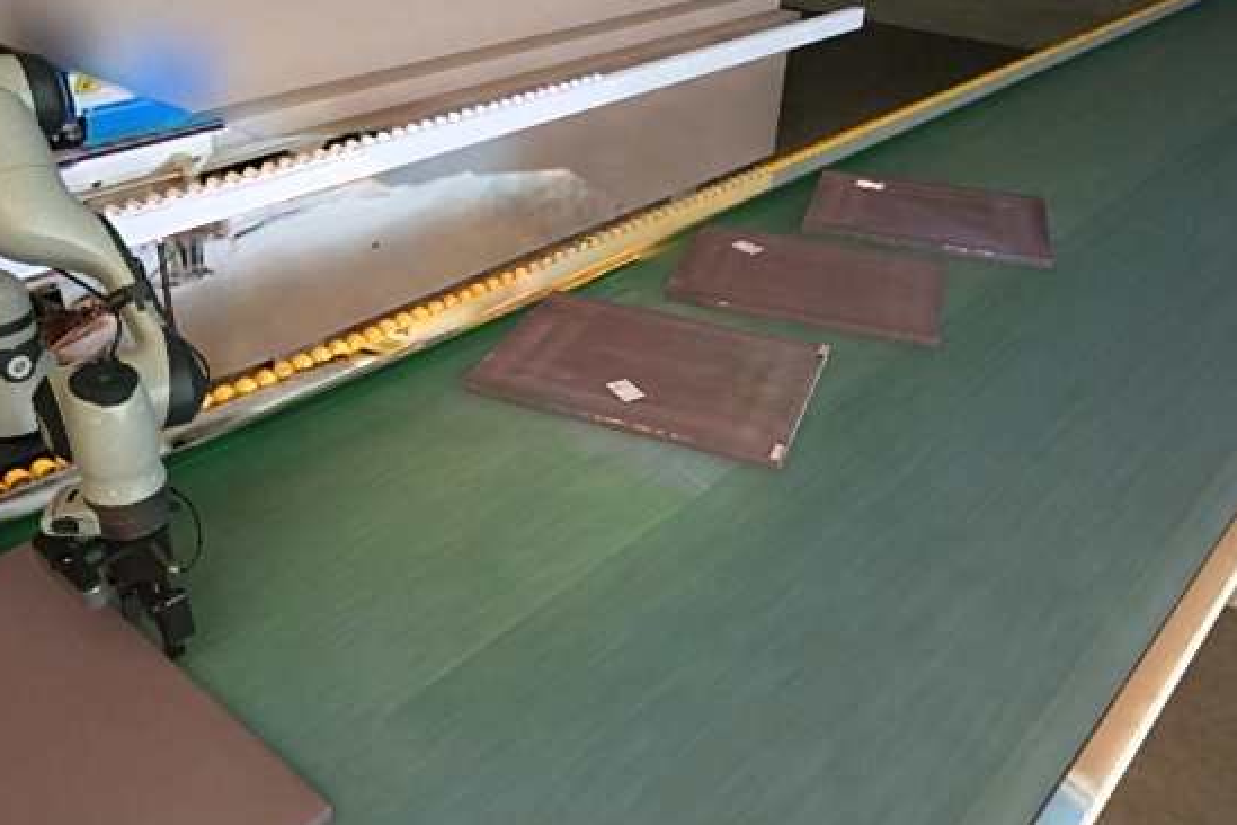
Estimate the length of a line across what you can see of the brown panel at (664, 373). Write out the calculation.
Real size ~ 52.9 cm
Edge pixels: (507, 334), (804, 408)
Size in the image = sqrt((804 - 507)**2 + (408 - 334)**2) = 306 px
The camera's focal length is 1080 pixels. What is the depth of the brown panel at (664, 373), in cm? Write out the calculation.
Depth = focal length * real size / size in the image = 1080 * 52.9 / 306 = 186.7 cm
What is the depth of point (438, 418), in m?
1.722
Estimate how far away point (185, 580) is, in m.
1.380
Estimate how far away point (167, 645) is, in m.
1.225
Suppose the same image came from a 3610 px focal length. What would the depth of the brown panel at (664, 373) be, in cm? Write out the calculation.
Depth = focal length * real size / size in the image = 3610 * 52.9 / 306 = 624.1 cm
